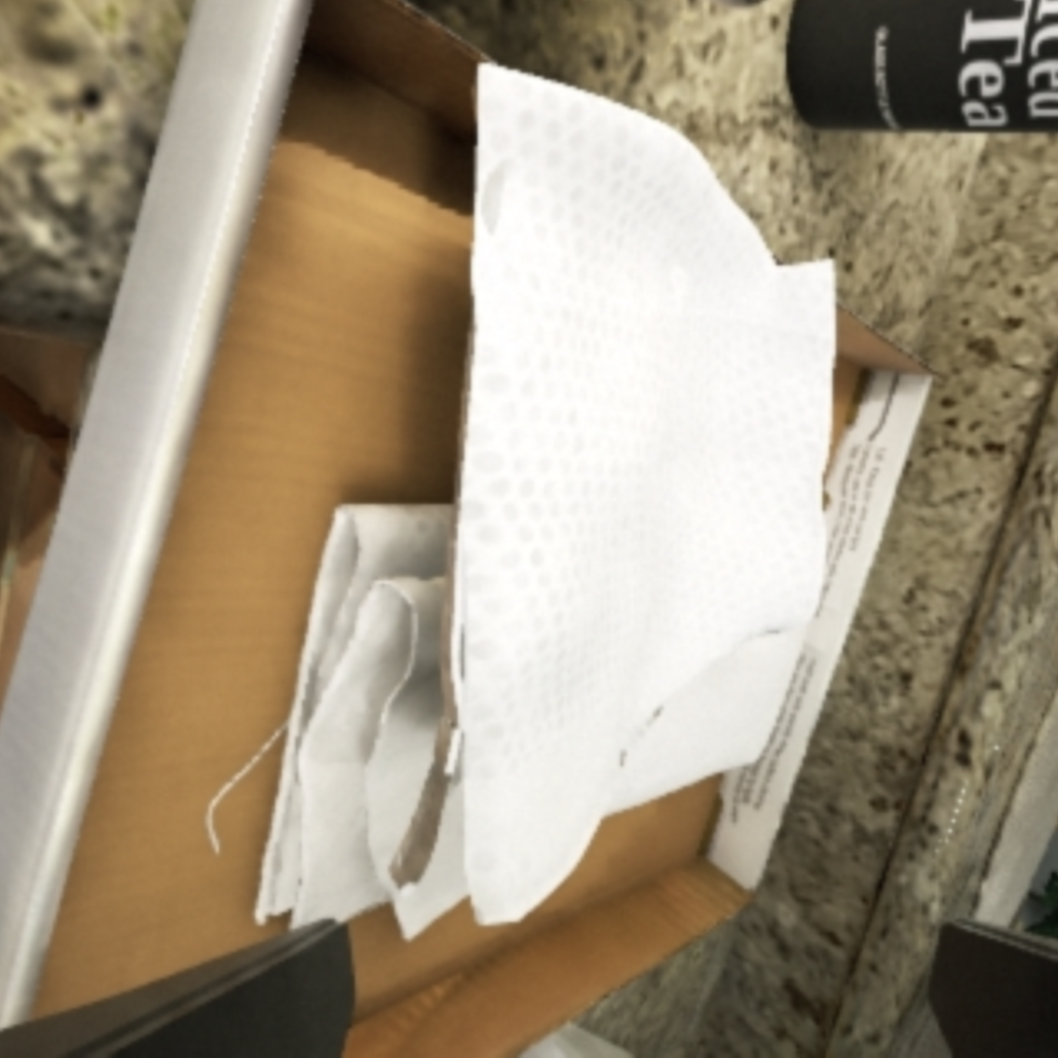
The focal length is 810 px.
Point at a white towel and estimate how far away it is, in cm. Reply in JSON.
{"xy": [668, 393], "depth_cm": 23.6}
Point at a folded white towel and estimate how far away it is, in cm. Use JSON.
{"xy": [353, 535], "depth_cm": 23.5}
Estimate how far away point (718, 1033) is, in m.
0.59
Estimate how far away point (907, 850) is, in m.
0.51
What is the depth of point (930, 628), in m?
0.52
